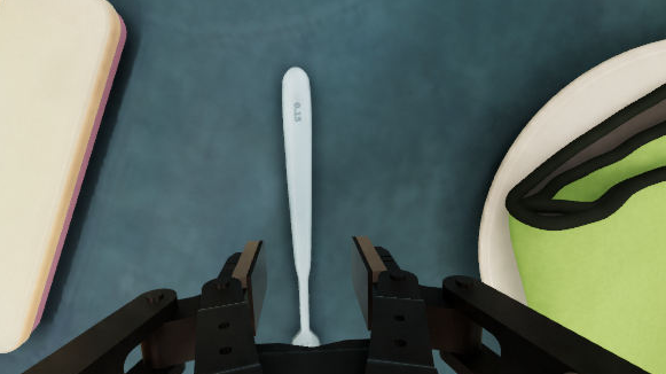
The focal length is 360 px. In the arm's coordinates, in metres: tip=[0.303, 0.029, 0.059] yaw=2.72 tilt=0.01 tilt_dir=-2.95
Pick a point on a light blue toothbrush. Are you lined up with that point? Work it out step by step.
Light blue toothbrush: pixel (297, 90)
Going straight down, the gripper lands at: (306, 226)
Error right in the picture ≈ -0.001 m
Error up in the picture ≈ 0.074 m
Picture right, in the arm's axes = (cos(yaw), sin(yaw)) = (cos(2.72), sin(2.72)) = (-0.912, 0.409)
Picture up, in the arm's axes = (-sin(yaw), cos(yaw)) = (-0.409, -0.912)
Move = error right * picture right + error up * picture up = -0.001 * (-0.912, 0.409) + 0.074 * (-0.409, -0.912) = (-0.029, -0.068) m
New position = tip + move = (0.303, 0.029) + (-0.029, -0.068) = (0.274, -0.039) m
Distance to move = sqrt((-0.029)^2 + (-0.068)^2) = 0.074 m
Lined up (within 0.02 m)? 0.074 >= 0.02, so no
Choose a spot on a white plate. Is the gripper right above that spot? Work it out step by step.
White plate: pixel (614, 88)
Going straight down, the gripper lands at: (306, 226)
Error right in the picture ≈ 0.160 m
Error up in the picture ≈ 0.068 m
Picture right, in the arm's axes = (cos(yaw), sin(yaw)) = (cos(2.72), sin(2.72)) = (-0.912, 0.409)
Picture up, in the arm's axes = (-sin(yaw), cos(yaw)) = (-0.409, -0.912)
Move = error right * picture right + error up * picture up = 0.160 * (-0.912, 0.409) + 0.068 * (-0.409, -0.912) = (-0.174, 0.003) m
New position = tip + move = (0.303, 0.029) + (-0.174, 0.003) = (0.129, 0.032) m
Distance to move = sqrt((-0.174)^2 + 0.003^2) = 0.174 m
Lined up (within 0.02 m)? 0.174 >= 0.02, so no
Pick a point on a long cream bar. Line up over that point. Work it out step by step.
Long cream bar: pixel (84, 169)
Going straight down, the gripper lands at: (306, 226)
Error right in the picture ≈ -0.120 m
Error up in the picture ≈ 0.037 m
Picture right, in the arm's axes = (cos(yaw), sin(yaw)) = (cos(2.72), sin(2.72)) = (-0.912, 0.409)
Picture up, in the arm's axes = (-sin(yaw), cos(yaw)) = (-0.409, -0.912)
Move = error right * picture right + error up * picture up = -0.120 * (-0.912, 0.409) + 0.037 * (-0.409, -0.912) = (0.094, -0.083) m
New position = tip + move = (0.303, 0.029) + (0.094, -0.083) = (0.397, -0.054) m
Distance to move = sqrt(0.094^2 + (-0.083)^2) = 0.125 m
Lined up already (within 0.02 m)? 0.125 >= 0.02, so no
